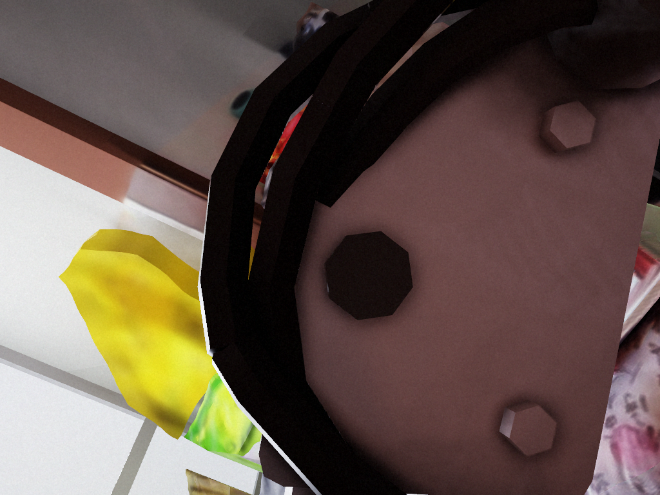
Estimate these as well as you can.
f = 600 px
(1) distance camera point column 577, row 131
Report lengths in cm.
Solution: 6.7 centimeters.
(2) distance camera the black power cord at column 282, row 207
Report lengths in cm.
Solution: 6.2 centimeters.
(3) distance camera point column 528, row 365
Report lengths in cm.
Solution: 6.9 centimeters.
(4) distance camera point column 539, row 208
Report lengths in cm.
Solution: 6.9 centimeters.
(5) distance camera point column 267, row 90
Report lengths in cm.
Solution: 6.8 centimeters.
(6) distance camera point column 600, row 491
Report lengths in cm.
Solution: 52.2 centimeters.
(7) Judge whether point column 267, row 158 lies more than 5 centimeters away from the camera. Return a boolean.
Solution: True
